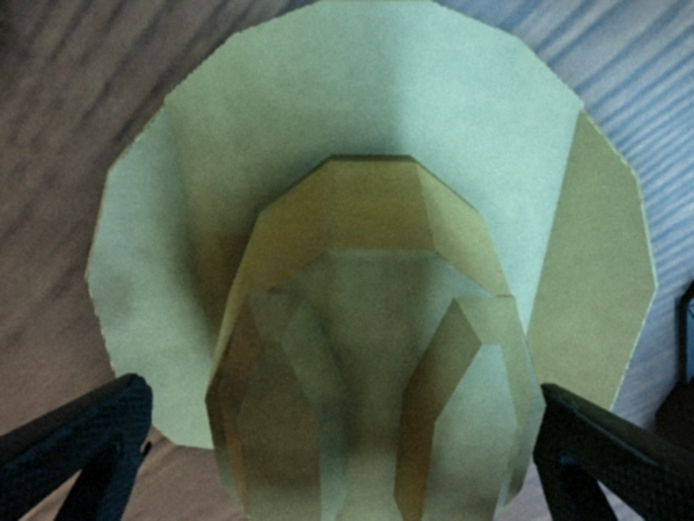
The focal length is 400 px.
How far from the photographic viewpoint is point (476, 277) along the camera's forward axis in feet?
0.213

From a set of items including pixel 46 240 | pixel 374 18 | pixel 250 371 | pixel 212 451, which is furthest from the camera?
pixel 212 451

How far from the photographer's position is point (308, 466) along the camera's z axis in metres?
0.073

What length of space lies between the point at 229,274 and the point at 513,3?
0.330 feet

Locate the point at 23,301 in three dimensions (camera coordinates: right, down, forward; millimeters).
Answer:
(-104, 13, 128)

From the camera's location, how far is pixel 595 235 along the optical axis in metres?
0.105

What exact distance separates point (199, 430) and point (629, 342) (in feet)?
0.448

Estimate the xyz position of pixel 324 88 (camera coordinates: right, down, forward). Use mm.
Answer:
(-5, -42, 97)

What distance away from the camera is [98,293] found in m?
0.104

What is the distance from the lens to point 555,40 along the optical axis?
9.5 centimetres

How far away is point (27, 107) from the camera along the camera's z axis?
103mm

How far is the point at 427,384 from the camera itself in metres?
0.069

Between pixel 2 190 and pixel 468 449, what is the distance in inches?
5.40

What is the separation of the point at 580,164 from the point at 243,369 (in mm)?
95

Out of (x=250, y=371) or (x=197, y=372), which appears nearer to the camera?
(x=250, y=371)

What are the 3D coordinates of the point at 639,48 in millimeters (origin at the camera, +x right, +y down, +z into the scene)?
(70, -51, 96)

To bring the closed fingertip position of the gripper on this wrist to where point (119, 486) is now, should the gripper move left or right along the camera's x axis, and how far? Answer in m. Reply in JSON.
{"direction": "left", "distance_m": 0.043}

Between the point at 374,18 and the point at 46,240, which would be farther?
the point at 46,240

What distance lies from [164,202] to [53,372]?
84 millimetres

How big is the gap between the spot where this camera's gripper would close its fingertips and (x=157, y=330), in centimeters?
5.9

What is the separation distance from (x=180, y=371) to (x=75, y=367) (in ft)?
0.143

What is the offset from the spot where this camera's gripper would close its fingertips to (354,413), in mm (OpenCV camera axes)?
(4, -2, -18)

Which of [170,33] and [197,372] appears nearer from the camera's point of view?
[170,33]

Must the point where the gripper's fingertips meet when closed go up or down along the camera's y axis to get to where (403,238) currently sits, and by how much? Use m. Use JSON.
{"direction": "up", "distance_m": 0.035}

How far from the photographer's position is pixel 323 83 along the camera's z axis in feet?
0.317

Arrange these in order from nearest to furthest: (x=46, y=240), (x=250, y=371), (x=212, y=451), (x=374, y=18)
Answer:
(x=250, y=371)
(x=374, y=18)
(x=46, y=240)
(x=212, y=451)

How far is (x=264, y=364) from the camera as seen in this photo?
0.209 feet
